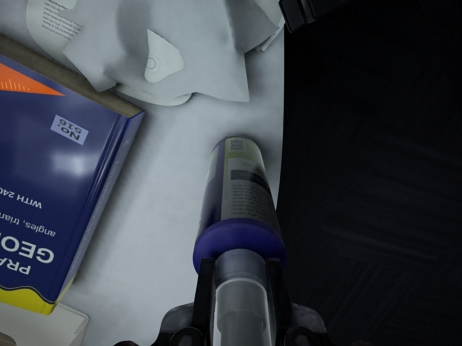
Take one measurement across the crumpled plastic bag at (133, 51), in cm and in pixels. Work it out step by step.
Physical size ~ 14.9 cm
Endpoints: (62, 51), (248, 51)
Size in the image = 248 - 62 = 186 px
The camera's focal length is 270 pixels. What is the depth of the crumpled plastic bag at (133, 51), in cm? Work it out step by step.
Distance from the camera = focal length * physical size / size in the image = 270 * 14.9 / 186 = 21.6 cm
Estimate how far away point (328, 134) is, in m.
1.01
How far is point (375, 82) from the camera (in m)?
0.94
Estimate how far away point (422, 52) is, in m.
0.91
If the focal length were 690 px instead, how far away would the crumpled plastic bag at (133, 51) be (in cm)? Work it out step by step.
Distance from the camera = focal length * physical size / size in the image = 690 * 14.9 / 186 = 55.3 cm
